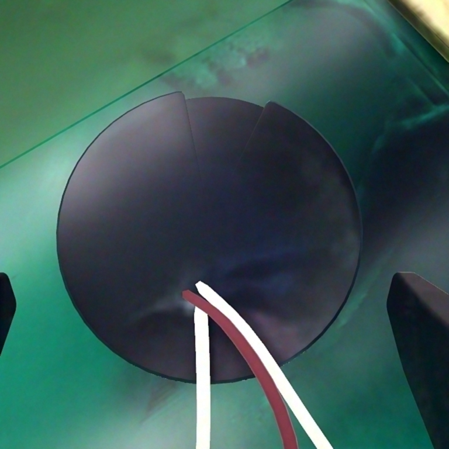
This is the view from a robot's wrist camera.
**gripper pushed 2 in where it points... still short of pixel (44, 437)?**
No

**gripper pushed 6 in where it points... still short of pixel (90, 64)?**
Yes

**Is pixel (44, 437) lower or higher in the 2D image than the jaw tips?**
Pixel (44, 437) is lower in the 2D image.

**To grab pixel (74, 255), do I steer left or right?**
That's left.

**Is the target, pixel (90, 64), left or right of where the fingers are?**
Going by the photo, left.

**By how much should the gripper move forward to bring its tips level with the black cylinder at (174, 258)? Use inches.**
Looks like 0.3 in.

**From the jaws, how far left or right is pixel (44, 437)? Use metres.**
0.072 m to the left, roughly.

